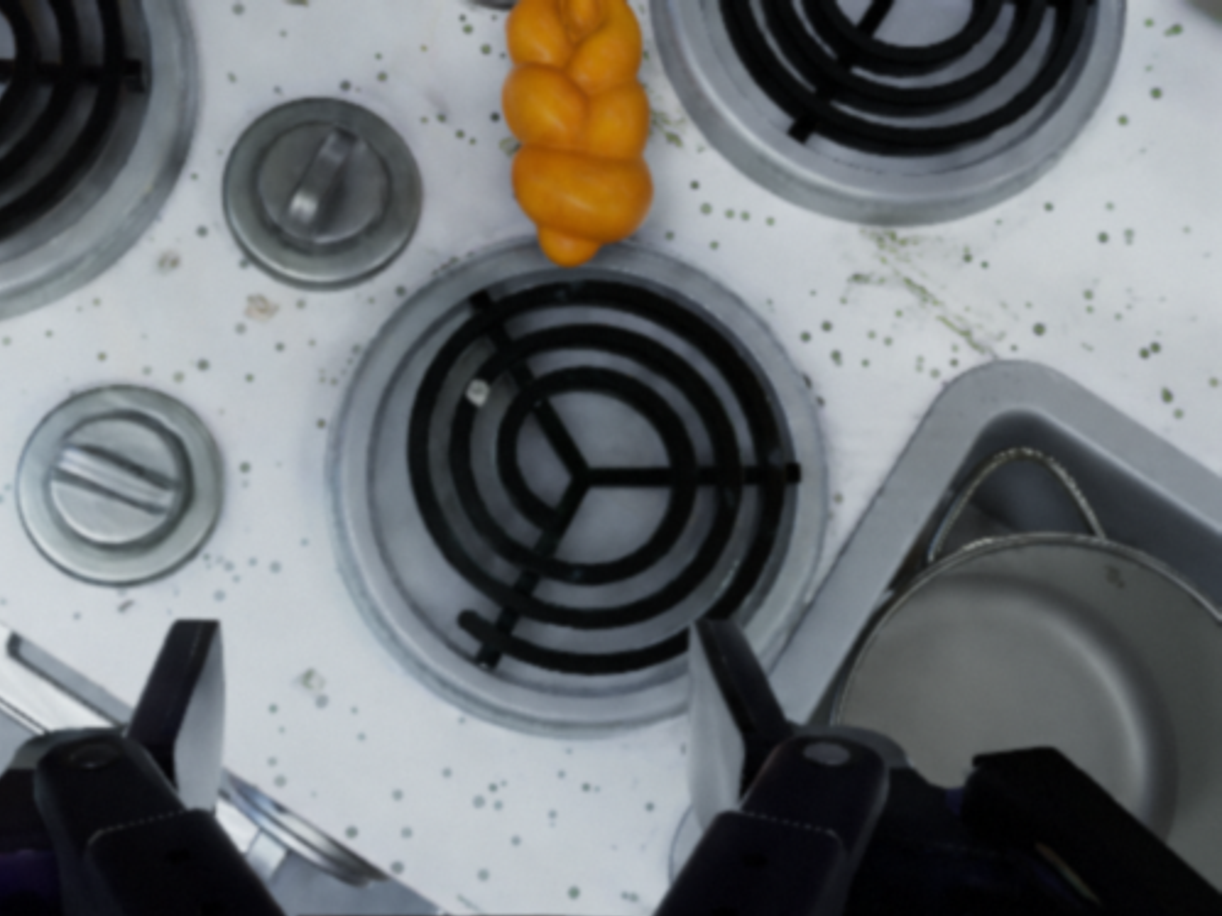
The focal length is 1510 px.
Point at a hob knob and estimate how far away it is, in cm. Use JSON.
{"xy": [309, 175], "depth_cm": 39.2}
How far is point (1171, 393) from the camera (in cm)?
42.3
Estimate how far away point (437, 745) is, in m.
0.396
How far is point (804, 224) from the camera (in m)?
0.422
